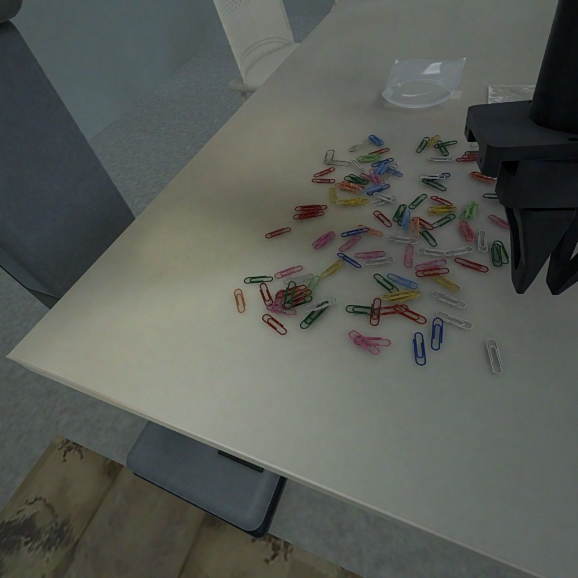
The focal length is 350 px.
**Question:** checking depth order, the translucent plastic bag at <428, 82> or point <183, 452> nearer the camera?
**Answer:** the translucent plastic bag at <428, 82>

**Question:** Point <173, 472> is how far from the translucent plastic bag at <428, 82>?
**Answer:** 112.0 cm

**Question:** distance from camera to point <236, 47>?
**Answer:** 139.2 cm

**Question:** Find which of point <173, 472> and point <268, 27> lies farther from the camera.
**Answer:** point <268, 27>

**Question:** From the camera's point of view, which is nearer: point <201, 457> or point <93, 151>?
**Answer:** point <93, 151>

